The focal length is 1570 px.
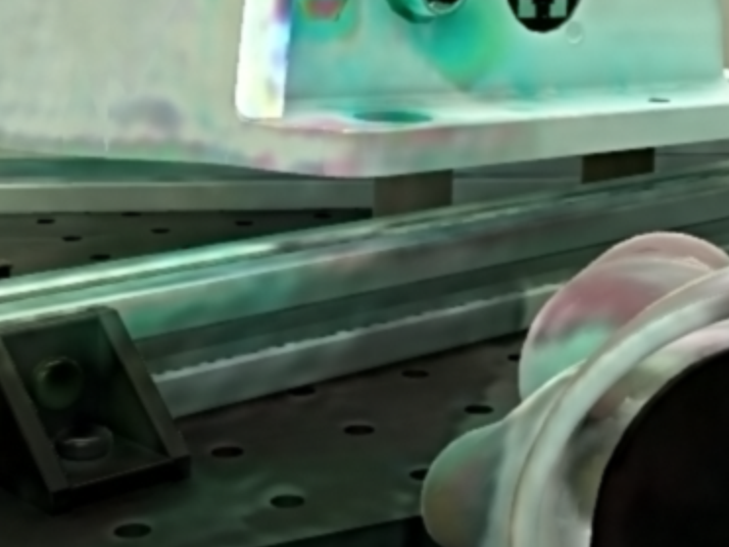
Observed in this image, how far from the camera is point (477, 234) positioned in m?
0.334

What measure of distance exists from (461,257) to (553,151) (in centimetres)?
3.4

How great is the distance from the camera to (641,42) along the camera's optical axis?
1.262 ft

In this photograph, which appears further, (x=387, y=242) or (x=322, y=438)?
(x=387, y=242)

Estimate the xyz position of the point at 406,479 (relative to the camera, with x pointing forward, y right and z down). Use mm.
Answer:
(263, 7, 34)

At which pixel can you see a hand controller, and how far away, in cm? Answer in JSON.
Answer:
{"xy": [624, 524], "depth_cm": 19.9}

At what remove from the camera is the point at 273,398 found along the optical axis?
0.305 metres

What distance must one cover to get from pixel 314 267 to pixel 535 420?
0.105 meters

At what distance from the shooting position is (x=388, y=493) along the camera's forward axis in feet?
0.845

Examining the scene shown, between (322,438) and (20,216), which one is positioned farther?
(20,216)

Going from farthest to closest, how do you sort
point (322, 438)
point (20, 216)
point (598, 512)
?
1. point (20, 216)
2. point (322, 438)
3. point (598, 512)

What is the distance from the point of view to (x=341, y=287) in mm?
311

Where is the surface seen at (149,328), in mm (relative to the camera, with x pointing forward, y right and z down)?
(283, -38, 10)

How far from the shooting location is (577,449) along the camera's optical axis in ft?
0.648

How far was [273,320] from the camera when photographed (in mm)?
311

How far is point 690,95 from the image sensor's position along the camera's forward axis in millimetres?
387

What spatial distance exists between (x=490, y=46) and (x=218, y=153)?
0.238 ft

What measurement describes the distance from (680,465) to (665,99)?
0.617 ft
